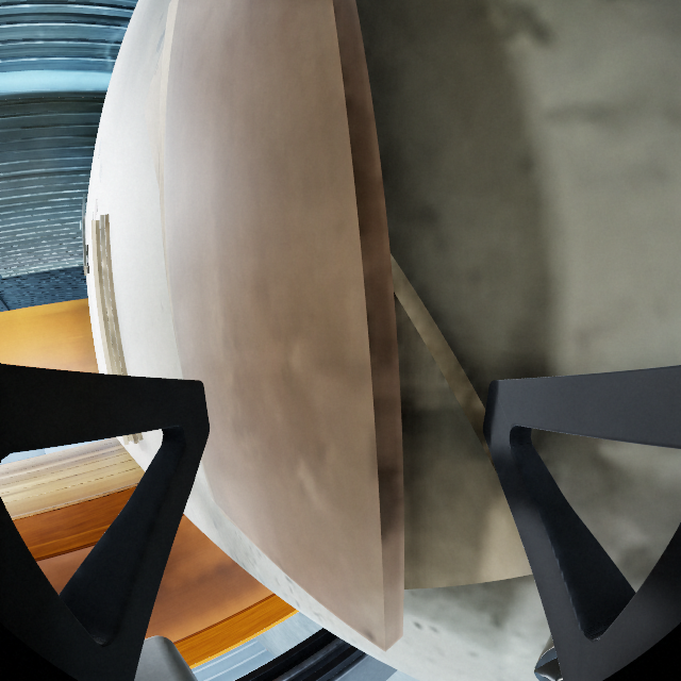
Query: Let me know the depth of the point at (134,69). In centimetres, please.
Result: I'd estimate 42 centimetres.
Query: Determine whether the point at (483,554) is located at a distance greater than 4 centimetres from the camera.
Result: yes
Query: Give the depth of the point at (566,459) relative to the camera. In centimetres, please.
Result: About 7 centimetres from the camera.
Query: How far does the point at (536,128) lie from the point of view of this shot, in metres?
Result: It's roughly 0.07 metres from the lens.
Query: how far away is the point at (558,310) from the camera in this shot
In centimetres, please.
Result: 7 centimetres from the camera.
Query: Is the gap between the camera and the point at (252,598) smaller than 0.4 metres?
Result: no
